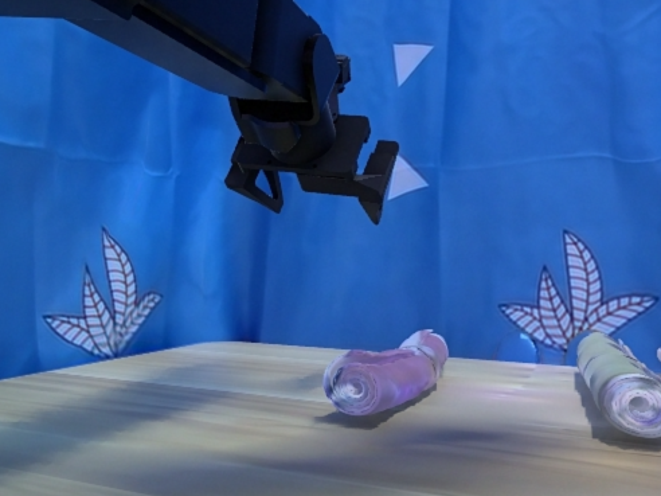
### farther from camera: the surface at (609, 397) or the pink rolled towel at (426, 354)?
The pink rolled towel at (426, 354)

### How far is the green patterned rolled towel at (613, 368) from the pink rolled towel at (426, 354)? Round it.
14 centimetres

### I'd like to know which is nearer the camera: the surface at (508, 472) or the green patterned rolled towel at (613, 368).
The surface at (508, 472)

